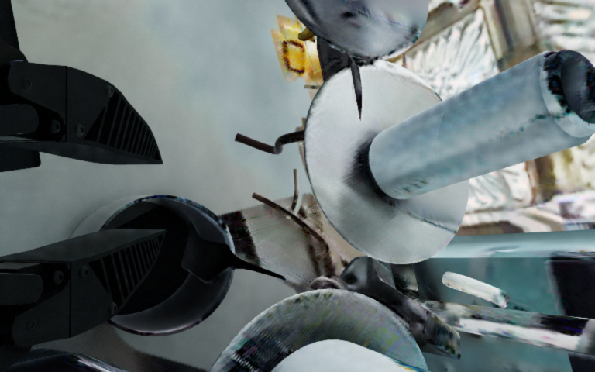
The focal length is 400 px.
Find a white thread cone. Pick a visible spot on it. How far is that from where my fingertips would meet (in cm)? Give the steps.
Where the fingertips would meet: pixel (136, 196), depth ≈ 17.9 cm
White thread cone: pixel (492, 136), depth ≈ 15.9 cm
Ahead = object depth − fingertip depth = 15.9 − 17.9 = -2.0 cm
Right of the fingertips ≈ 14.8 cm
Down from the fingertips ≈ -2.4 cm
Distance = √(ahead² + right² + down²) = √((-2.0)² + 14.8² + (-2.4)²) = 15.1 cm
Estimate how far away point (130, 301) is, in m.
0.273
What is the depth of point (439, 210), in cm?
25.0
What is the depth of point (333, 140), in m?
0.224
